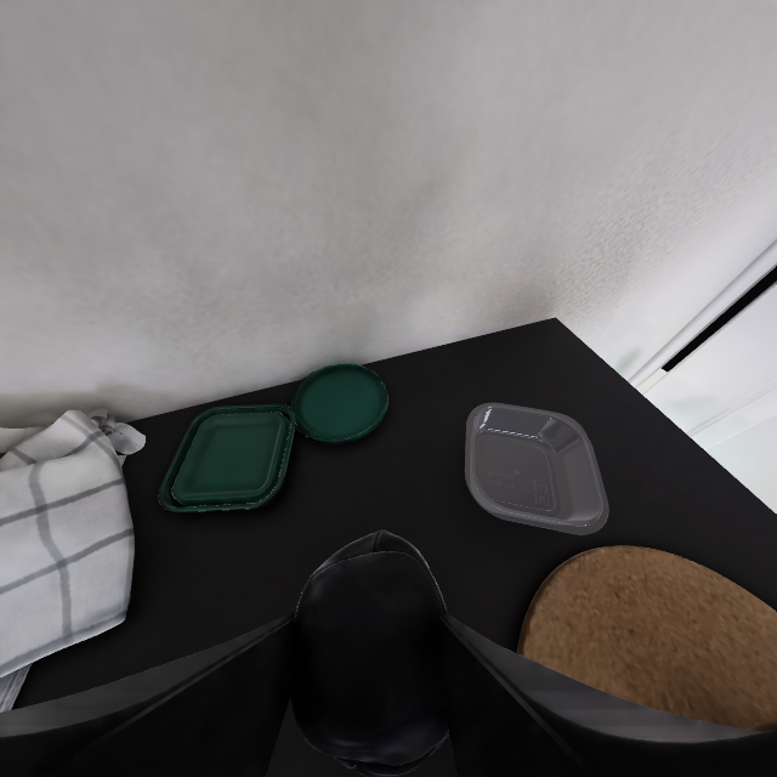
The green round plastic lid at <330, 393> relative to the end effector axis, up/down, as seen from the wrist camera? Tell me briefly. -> Should be 1.3 inches up.
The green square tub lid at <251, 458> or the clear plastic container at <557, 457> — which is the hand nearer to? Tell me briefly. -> That's the green square tub lid.
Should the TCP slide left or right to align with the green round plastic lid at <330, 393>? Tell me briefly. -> The green round plastic lid at <330, 393>? left.
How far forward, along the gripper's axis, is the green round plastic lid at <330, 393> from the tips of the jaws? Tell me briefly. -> 7.5 inches more.
